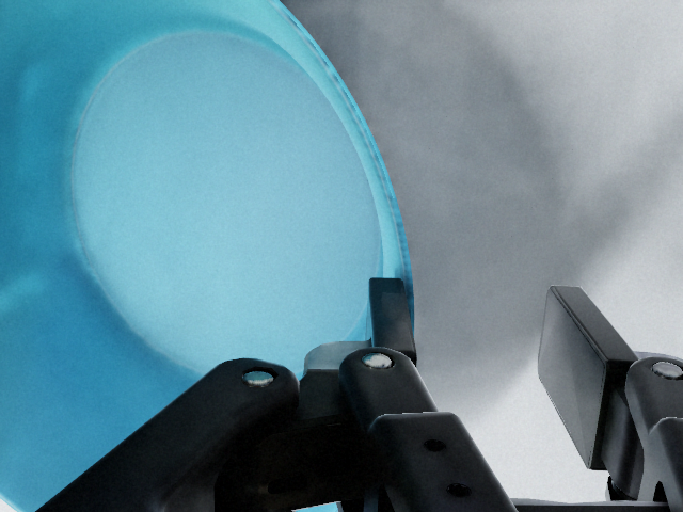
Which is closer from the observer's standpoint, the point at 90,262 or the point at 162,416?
the point at 162,416

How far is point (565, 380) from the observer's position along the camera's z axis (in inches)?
6.16

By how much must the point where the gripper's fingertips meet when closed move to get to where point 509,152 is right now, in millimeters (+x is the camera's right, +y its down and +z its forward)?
(18, -43, 45)

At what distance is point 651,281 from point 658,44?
0.061 metres

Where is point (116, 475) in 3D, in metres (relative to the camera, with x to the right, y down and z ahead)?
(-0.027, 0.026, 0.097)

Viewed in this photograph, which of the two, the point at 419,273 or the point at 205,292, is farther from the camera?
the point at 205,292

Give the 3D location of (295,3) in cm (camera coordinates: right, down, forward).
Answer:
(-1.3, -7.2, 23.0)

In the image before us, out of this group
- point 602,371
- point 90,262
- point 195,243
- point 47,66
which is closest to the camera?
point 602,371

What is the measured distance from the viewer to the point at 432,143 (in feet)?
0.744

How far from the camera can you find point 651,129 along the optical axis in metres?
0.203

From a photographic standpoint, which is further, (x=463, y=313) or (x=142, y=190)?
(x=142, y=190)

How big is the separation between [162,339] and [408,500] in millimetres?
208

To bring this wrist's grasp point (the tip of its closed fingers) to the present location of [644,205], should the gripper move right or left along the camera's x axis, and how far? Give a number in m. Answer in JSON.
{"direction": "right", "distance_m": 0.051}

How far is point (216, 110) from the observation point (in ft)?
0.814

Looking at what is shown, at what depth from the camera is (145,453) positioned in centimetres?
10.1

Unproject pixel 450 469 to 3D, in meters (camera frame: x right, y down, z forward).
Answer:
(0.013, 0.025, 0.093)

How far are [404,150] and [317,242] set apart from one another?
0.041 metres

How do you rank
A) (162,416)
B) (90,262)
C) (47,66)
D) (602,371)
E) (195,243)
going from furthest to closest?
1. (90,262)
2. (195,243)
3. (47,66)
4. (602,371)
5. (162,416)

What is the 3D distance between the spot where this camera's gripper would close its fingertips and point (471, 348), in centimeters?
6.9

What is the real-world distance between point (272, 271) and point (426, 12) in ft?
0.307

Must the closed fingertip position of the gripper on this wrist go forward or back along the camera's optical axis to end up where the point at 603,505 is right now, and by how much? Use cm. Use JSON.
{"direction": "back", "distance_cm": 7.4}

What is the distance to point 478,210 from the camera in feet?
0.746

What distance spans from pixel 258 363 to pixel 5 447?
0.519 ft

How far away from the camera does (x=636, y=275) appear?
21.6cm

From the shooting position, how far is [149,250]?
0.901 ft

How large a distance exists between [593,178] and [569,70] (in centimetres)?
2.9

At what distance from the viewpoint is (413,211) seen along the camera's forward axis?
0.235m
